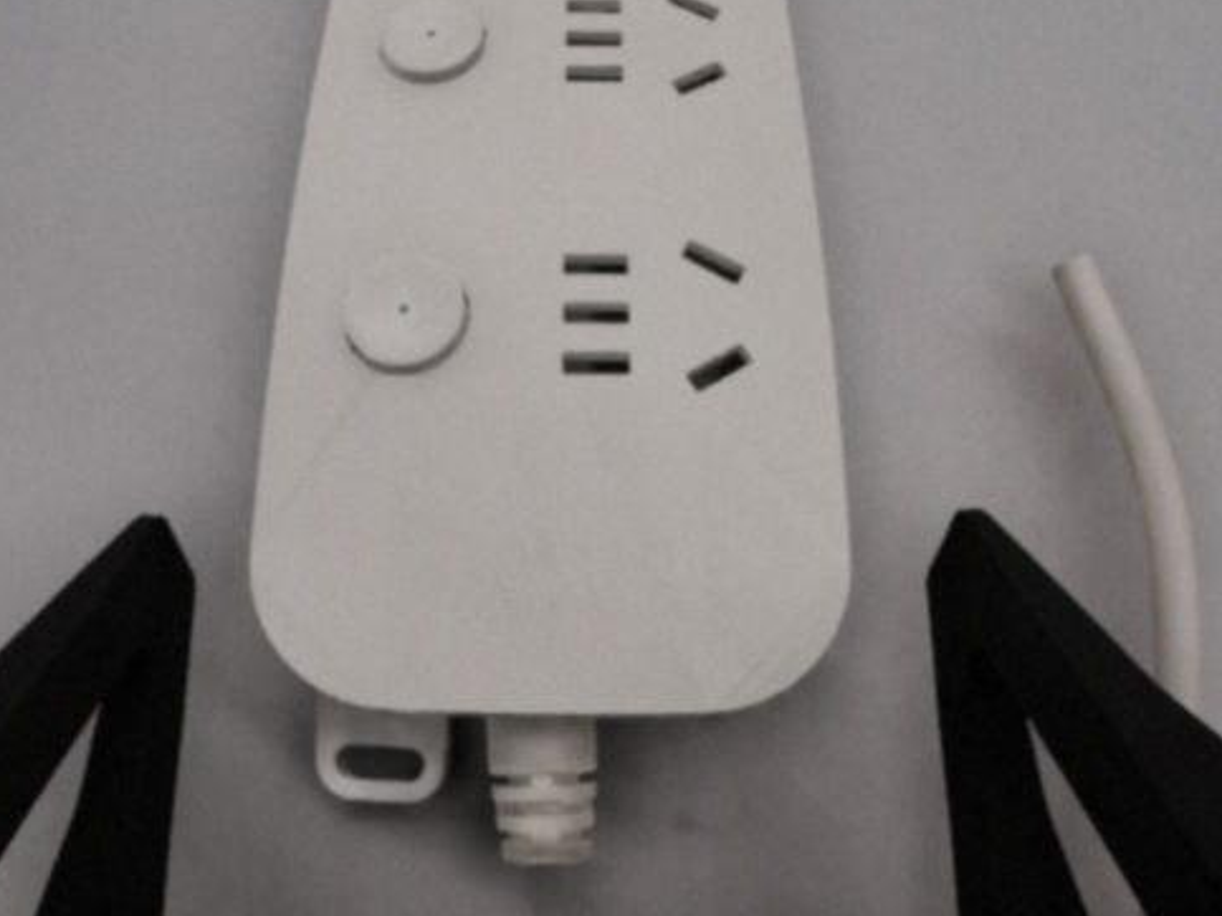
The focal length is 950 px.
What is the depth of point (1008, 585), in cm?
8.4
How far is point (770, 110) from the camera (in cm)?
12.2
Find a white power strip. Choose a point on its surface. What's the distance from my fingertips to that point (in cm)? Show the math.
Where the fingertips would meet: pixel (552, 554), depth ≈ 10.4 cm
White power strip: pixel (550, 185), depth ≈ 11.8 cm
Ahead = object depth − fingertip depth = 11.8 − 10.4 = 1.4 cm
Right of the fingertips ≈ -0.1 cm
Down from the fingertips ≈ -4.3 cm
Total distance = √(ahead² + right² + down²) = √(1.4² + (-0.1)² + (-4.3)²) = 4.5 cm
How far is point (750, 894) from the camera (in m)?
0.12
